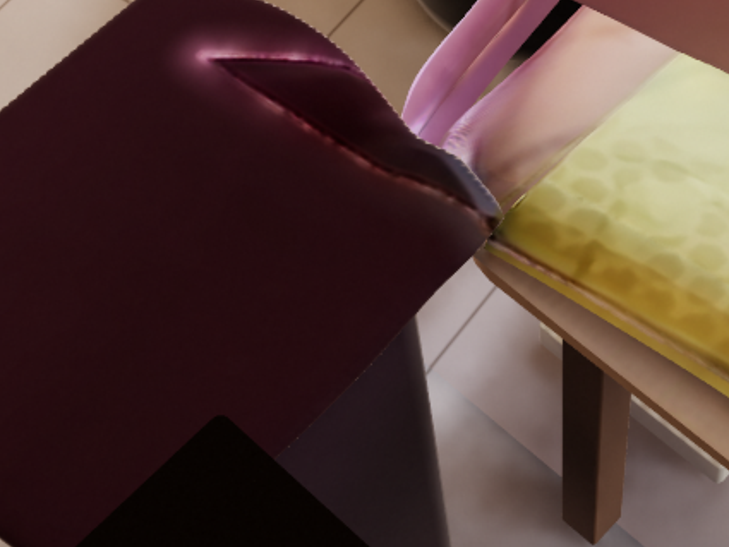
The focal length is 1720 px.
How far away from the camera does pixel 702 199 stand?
0.982m

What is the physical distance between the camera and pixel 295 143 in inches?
39.49

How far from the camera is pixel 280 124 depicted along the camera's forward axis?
3.314 ft

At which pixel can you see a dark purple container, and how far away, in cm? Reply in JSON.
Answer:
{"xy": [168, 306], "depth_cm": 95.8}

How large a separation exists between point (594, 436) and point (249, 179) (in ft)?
1.163

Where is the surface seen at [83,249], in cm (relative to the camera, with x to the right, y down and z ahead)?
(-15.9, -1.4, 98.1)

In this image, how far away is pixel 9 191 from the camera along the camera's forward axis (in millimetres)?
1006

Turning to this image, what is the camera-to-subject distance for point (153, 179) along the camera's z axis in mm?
999

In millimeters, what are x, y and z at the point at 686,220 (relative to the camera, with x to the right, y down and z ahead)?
(184, -30, 973)

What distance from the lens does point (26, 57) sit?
66.64 inches

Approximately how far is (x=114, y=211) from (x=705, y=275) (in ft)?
1.108

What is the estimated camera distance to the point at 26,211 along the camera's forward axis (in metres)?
0.997

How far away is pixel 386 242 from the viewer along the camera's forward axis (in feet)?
3.167
